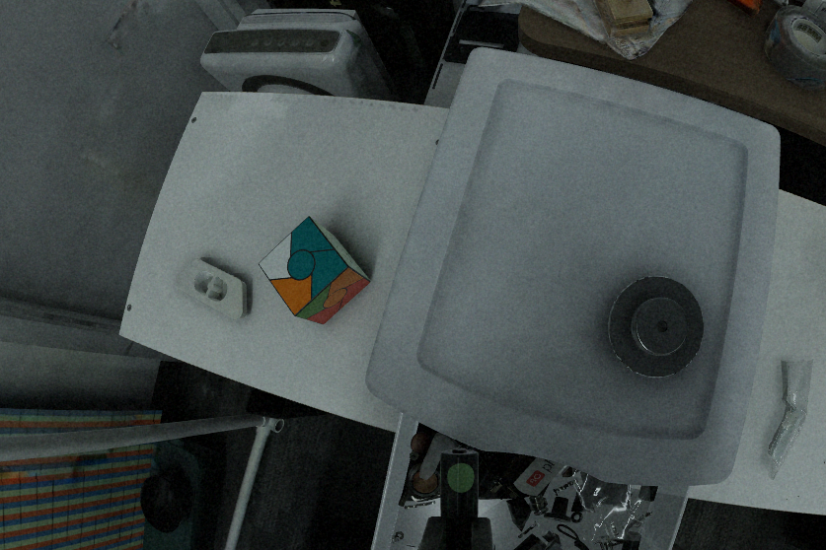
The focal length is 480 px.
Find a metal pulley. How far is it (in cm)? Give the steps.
Position in the image: (667, 343)
Opposite edges: (655, 276), (655, 377)
Size in pixels = 377 − 276 = 101 px
Actual size ≈ 4.3 cm
Depth = focal length × actual size ÷ size in pixels = 480 × 4.3 ÷ 101 = 20.4 cm
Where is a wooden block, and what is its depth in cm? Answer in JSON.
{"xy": [628, 6], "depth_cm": 45.6}
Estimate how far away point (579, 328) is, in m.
0.21
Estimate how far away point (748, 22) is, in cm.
49.1
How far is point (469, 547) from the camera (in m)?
0.16
